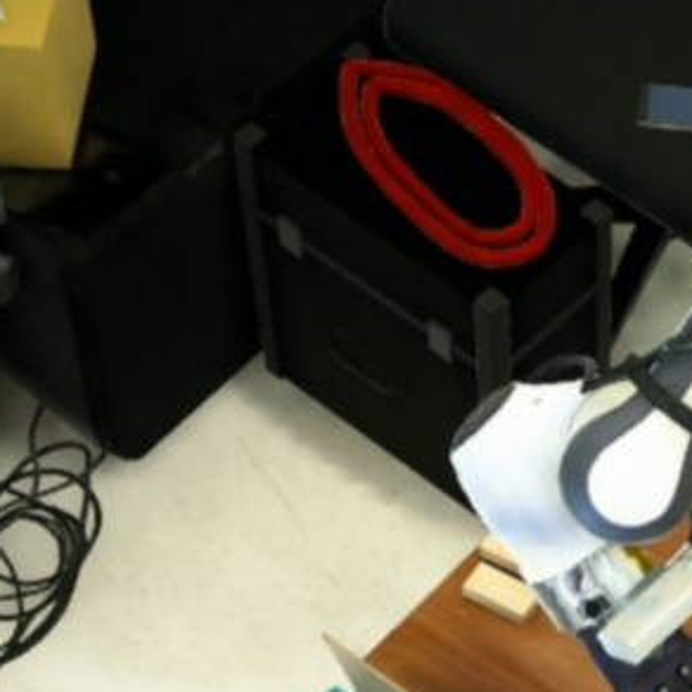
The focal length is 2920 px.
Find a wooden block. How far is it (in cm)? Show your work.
Pixel: (501, 588)
Edges: (469, 577), (535, 610)
Span in the image = sqrt((535 - 469)^2 + (610 - 577)^2) = 74 px
Physical span: about 6.3 cm
Depth = focal length * physical span / span in the image = 2920 * 6.3 / 74 = 248.6 cm
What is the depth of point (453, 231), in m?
3.127
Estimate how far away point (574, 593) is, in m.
2.194
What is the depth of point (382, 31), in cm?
337.4
